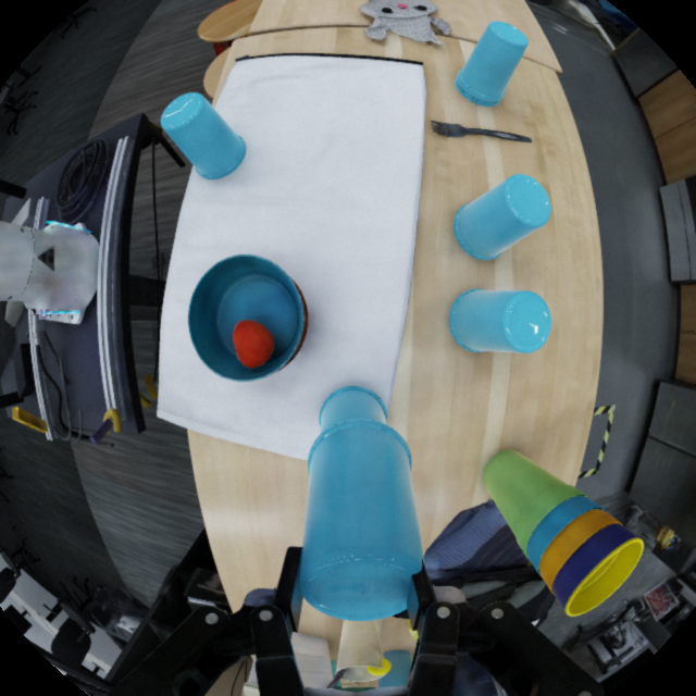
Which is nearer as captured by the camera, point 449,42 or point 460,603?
point 460,603

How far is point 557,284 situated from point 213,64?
1.106m

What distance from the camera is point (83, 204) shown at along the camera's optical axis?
0.371 m

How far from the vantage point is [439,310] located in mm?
335

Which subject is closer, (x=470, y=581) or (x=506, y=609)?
(x=506, y=609)

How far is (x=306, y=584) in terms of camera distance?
3.74 inches

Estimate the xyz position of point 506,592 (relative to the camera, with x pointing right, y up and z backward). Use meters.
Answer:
(0.260, -0.400, -0.324)

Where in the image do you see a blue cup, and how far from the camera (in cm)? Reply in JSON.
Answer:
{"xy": [222, 158], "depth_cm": 28.7}

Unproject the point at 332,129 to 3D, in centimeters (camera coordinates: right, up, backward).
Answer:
(-2.0, 28.0, -31.3)

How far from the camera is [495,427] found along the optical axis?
13.65 inches

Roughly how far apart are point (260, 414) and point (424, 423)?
0.655 ft

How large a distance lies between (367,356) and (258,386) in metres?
0.134

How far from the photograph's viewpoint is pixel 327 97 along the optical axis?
30.7 cm

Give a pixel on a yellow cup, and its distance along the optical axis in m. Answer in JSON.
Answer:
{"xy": [605, 564], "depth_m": 0.153}

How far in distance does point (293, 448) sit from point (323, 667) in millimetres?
454

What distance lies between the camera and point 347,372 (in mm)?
340

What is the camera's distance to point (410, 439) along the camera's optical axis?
349mm

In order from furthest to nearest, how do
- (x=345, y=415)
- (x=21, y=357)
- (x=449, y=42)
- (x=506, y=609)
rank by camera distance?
(x=21, y=357) > (x=449, y=42) > (x=345, y=415) > (x=506, y=609)

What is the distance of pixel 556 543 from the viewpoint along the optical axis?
170 millimetres
